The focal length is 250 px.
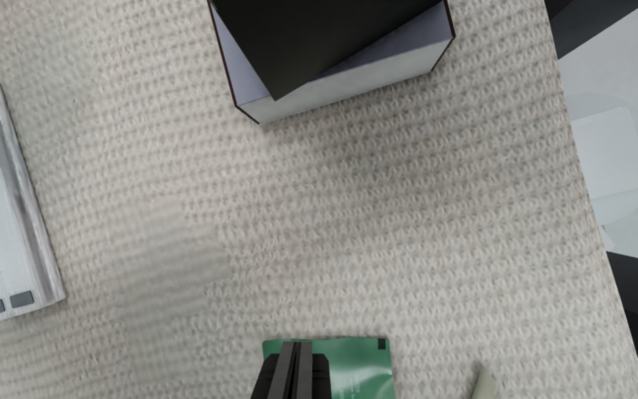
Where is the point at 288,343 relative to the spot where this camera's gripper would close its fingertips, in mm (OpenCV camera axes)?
(-4, -11, 2)

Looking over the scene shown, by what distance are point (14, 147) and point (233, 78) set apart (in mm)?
221

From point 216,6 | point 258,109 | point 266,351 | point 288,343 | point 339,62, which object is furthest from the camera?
point 266,351

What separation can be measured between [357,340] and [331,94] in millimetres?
175

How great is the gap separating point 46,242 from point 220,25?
0.763ft

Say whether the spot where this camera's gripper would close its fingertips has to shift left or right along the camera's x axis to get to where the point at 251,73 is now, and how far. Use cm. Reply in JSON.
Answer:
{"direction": "left", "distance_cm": 3.1}

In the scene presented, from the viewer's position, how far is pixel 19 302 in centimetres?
20.0

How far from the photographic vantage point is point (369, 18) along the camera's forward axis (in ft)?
0.376

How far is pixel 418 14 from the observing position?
0.134 m

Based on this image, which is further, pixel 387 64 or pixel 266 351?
pixel 266 351

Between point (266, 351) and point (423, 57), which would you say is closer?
point (423, 57)

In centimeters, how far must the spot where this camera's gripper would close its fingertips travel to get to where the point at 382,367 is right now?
9.4

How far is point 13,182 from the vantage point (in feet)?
0.674

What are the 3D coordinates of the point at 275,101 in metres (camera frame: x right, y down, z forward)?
(-0.028, -0.062, 0.157)

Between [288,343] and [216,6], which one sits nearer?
[216,6]

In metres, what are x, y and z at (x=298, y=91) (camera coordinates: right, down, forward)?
(-0.013, -0.066, 0.151)

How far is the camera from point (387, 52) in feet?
0.449

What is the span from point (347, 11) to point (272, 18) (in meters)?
0.036

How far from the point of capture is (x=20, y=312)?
201 millimetres

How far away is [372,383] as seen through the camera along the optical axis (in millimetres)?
174

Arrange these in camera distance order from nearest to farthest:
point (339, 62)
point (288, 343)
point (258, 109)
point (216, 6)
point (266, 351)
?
point (216, 6) < point (288, 343) < point (339, 62) < point (258, 109) < point (266, 351)

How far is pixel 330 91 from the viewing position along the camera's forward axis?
163mm

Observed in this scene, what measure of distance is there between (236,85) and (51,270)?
0.742ft

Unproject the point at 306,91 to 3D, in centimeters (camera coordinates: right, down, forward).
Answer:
(-0.8, -6.7, 15.4)

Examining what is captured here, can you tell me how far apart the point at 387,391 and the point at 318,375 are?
0.112 meters

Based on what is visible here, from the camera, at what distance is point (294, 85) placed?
5.41 inches

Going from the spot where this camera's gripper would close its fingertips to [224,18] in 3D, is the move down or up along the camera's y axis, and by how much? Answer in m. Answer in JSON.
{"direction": "up", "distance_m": 0.132}
